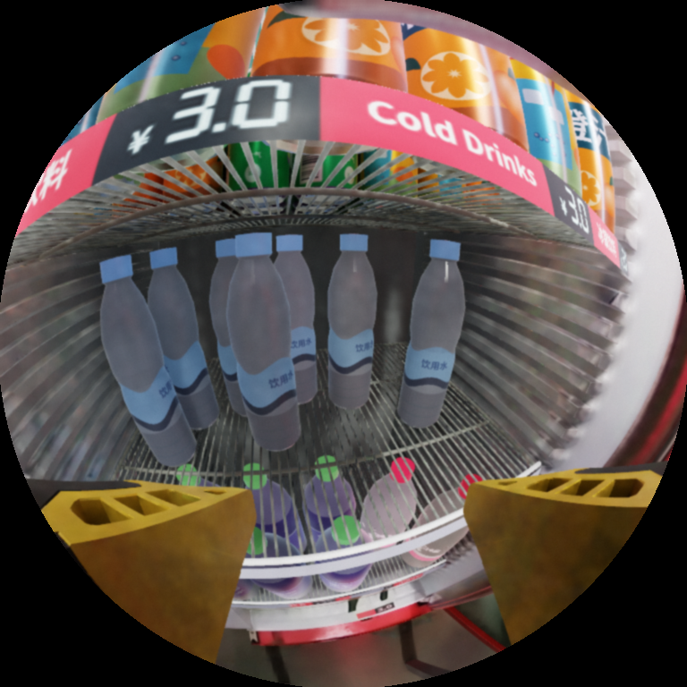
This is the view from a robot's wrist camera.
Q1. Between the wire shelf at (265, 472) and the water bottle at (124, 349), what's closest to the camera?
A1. water bottle

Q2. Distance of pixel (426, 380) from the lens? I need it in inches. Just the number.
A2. 9.4

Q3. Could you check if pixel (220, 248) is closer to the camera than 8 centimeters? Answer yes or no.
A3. no

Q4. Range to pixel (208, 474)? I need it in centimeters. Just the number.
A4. 19.6

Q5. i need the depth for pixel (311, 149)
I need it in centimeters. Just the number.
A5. 7.4

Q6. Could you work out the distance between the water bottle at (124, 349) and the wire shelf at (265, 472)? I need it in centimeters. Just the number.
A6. 17.6

